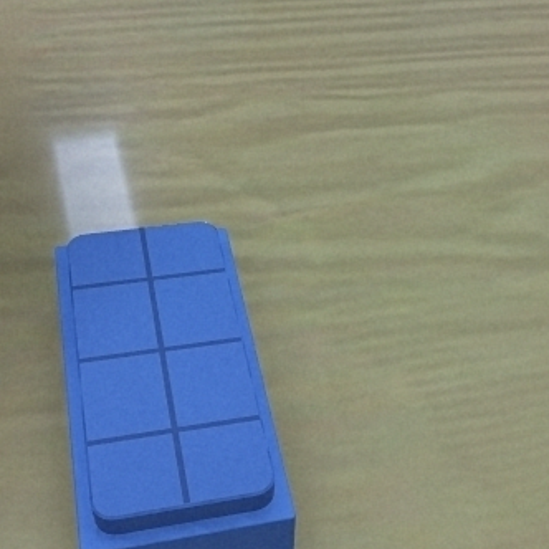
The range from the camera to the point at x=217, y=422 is 0.145 m.
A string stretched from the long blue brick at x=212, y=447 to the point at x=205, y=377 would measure 0.013 m.
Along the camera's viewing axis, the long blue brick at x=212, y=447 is 0.142 m out.
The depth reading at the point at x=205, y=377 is 0.151 m.
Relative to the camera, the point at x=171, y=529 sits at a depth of 0.137 m.
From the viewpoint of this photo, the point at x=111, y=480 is 0.138 m away.
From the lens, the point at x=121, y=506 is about 0.135 m away.
